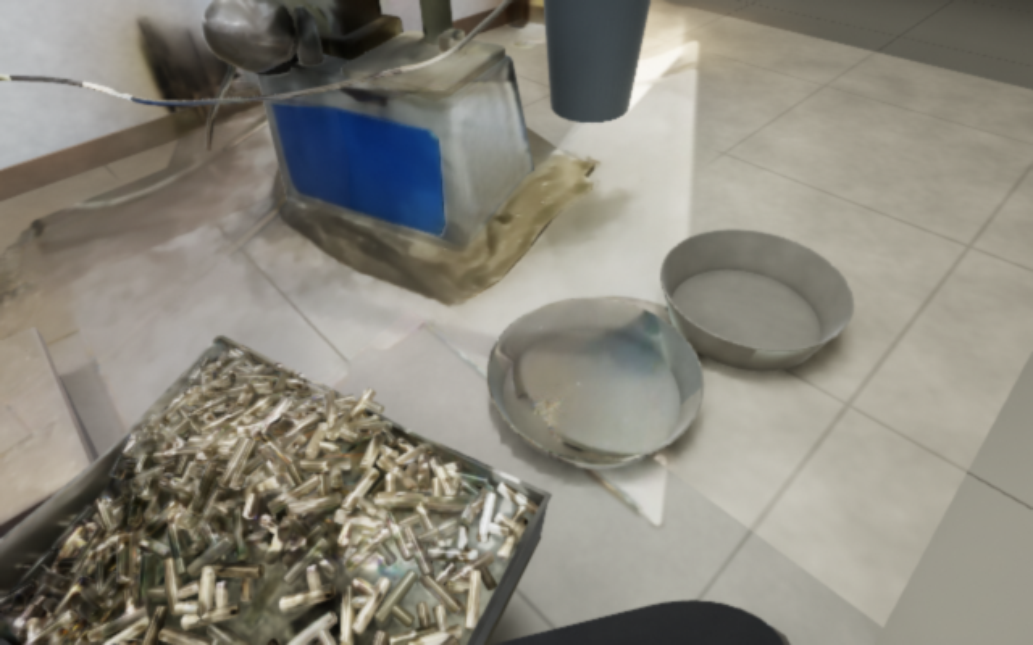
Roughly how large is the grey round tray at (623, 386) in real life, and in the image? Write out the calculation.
Physical span ≈ 35.3 cm
Opposite edges: (487, 383), (703, 383)
Apparent span = 703 − 487 = 216 px
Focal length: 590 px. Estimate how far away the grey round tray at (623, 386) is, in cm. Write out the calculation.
Distance = focal length × physical span / apparent span = 590 × 35.3 / 216 = 96.4 cm
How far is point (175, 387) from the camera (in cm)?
70.2
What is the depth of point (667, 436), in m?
0.94
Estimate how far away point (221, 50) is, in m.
1.08
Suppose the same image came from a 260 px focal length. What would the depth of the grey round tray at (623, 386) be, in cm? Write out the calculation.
Distance = focal length × physical span / apparent span = 260 × 35.3 / 216 = 42.5 cm
